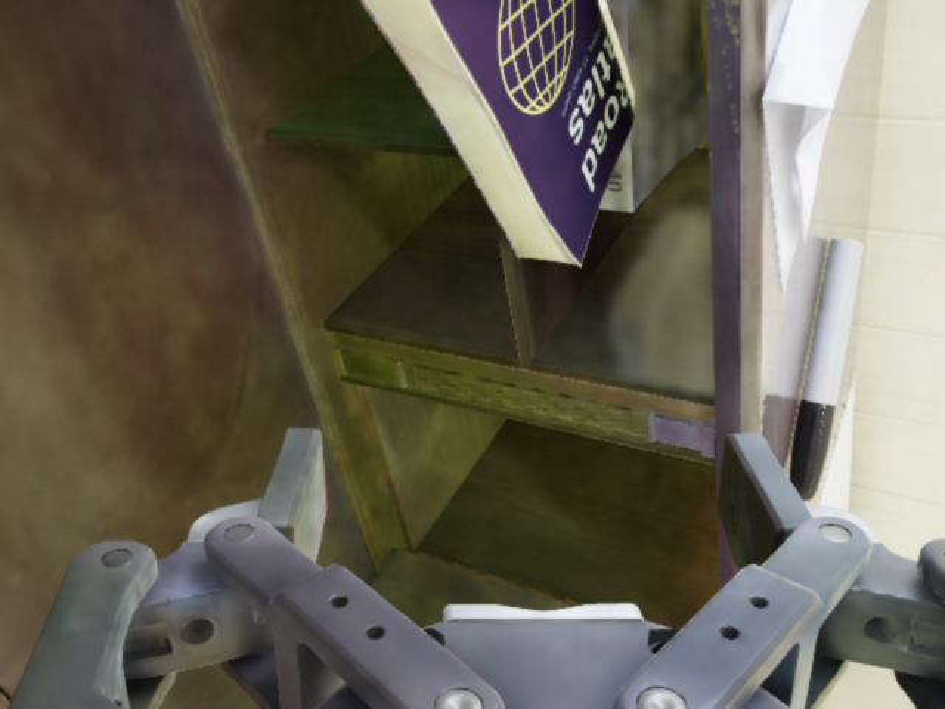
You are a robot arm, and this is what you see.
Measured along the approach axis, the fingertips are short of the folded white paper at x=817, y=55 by 16 centimetres.
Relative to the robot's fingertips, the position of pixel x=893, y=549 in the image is lower.
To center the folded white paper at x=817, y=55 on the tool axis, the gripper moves 11 centimetres right and 7 centimetres up.
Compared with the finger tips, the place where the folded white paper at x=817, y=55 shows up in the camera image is higher.
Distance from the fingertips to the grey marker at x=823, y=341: 33 centimetres.
